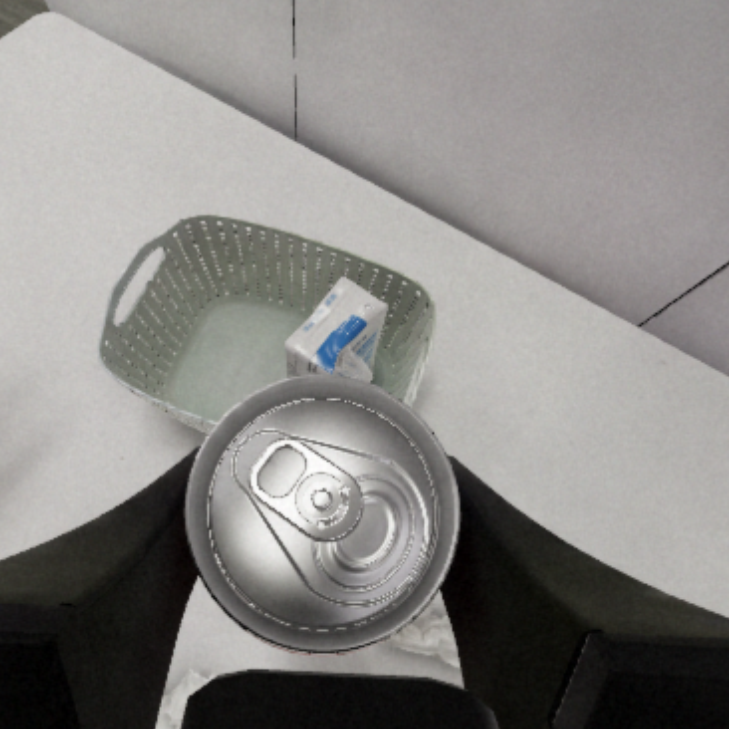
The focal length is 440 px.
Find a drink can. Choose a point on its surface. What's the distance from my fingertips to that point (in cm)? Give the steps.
Where the fingertips would meet: pixel (321, 483), depth ≈ 12.2 cm
Drink can: pixel (329, 530), depth ≈ 8.6 cm
Ahead = object depth − fingertip depth = 8.6 − 12.2 = -3.6 cm
Right of the fingertips ≈ 0.1 cm
Down from the fingertips ≈ 0.3 cm
Total distance = √(ahead² + right² + down²) = √((-3.6)² + 0.1² + 0.3²) = 3.6 cm
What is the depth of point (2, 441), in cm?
36.3
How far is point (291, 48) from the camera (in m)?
0.41
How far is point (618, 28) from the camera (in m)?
0.26
